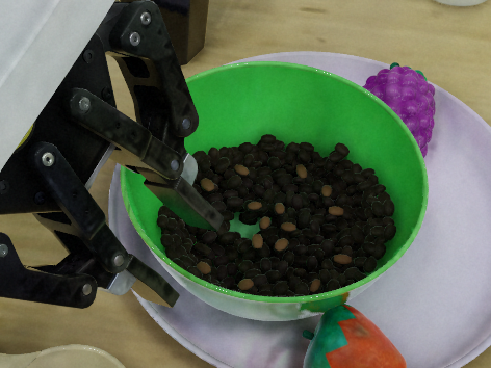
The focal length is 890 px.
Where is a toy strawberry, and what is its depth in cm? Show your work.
Position in the image: (341, 327)
Edge pixels: (308, 348), (394, 345)
Size in the image = sqrt((394 - 308)^2 + (348 - 345)^2) = 86 px
Actual size: about 4.4 cm
Distance = focal length * actual size / size in the image = 890 * 4.4 / 86 = 45.5 cm
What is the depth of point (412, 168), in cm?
47.3
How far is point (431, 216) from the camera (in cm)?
53.2
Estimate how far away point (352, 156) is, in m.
0.514
